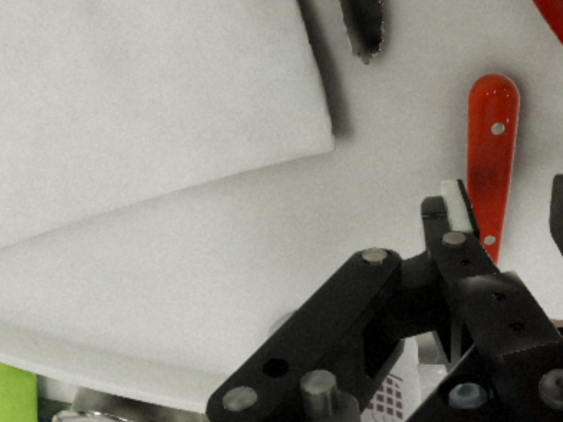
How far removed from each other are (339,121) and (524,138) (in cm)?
6.7

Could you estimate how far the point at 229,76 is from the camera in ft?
0.563

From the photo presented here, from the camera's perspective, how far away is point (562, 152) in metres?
0.178

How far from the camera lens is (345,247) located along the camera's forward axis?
0.740 ft

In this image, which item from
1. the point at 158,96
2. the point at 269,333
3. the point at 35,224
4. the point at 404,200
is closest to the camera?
the point at 158,96

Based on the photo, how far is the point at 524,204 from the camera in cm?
19.7

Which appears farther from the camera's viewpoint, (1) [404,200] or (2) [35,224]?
(2) [35,224]

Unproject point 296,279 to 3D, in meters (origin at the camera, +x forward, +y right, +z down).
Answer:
(0.243, 0.007, 0.031)

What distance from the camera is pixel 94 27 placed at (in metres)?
0.169

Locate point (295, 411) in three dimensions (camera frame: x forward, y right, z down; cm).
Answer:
(8.4, 0.1, 3.3)

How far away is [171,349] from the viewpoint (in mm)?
299

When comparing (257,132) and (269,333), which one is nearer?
(257,132)

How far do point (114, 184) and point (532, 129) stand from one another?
0.530 ft

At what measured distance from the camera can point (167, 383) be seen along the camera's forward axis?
29.8 centimetres

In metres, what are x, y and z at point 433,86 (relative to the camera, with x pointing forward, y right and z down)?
(0.170, 0.050, -0.041)

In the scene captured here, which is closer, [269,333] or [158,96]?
[158,96]

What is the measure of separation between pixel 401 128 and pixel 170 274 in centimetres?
13.2

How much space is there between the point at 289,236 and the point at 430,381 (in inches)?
4.07

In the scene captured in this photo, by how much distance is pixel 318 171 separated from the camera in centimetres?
20.1

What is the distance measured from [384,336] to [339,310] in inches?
0.81

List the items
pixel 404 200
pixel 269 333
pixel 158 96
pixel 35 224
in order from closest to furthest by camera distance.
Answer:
pixel 158 96 < pixel 404 200 < pixel 35 224 < pixel 269 333

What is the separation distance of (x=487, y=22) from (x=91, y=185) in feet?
0.534

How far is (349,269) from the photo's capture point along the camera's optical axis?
114 mm
